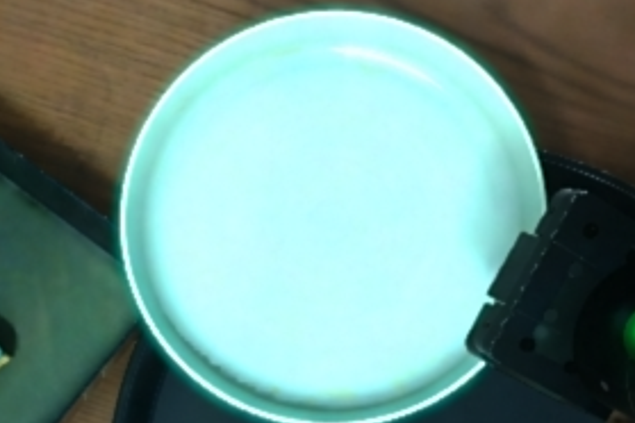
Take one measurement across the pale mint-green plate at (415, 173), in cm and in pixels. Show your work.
Physical span ~ 18.6 cm
Opposite edges: (247, 409), (403, 23)
Apparent span = sqrt((403 - 247)**2 + (409 - 23)**2) = 416 px
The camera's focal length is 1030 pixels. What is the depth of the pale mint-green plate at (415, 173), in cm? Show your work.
Depth = focal length * physical span / apparent span = 1030 * 18.6 / 416 = 46.1 cm
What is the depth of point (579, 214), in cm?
34.1
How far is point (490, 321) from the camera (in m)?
0.351
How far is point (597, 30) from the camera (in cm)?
60.0
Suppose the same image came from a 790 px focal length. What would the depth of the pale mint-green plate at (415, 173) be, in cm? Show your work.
Depth = focal length * physical span / apparent span = 790 * 18.6 / 416 = 35.3 cm
